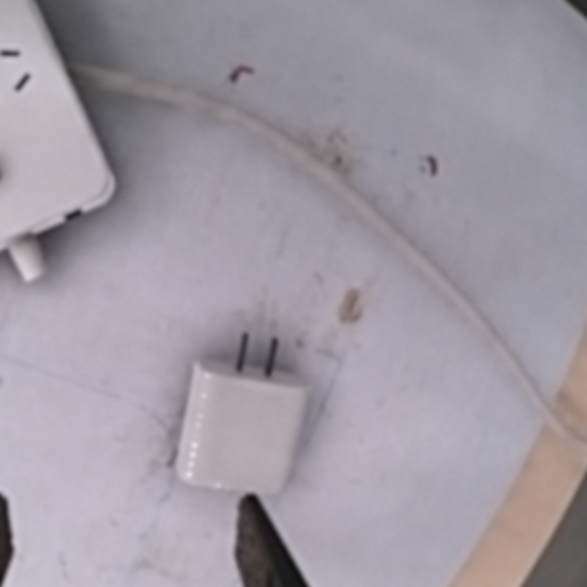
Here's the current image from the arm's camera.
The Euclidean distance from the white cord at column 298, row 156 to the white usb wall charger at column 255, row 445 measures 4.8 inches.
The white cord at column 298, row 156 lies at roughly 8.9 inches from the camera.
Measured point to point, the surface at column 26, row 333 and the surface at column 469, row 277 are 8.3 inches apart.
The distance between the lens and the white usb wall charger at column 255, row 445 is 8.4 inches.
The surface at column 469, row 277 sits 10.4 inches from the camera.
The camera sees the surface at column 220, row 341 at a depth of 9.1 inches.
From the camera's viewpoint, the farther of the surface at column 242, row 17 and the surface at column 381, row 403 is the surface at column 381, row 403.
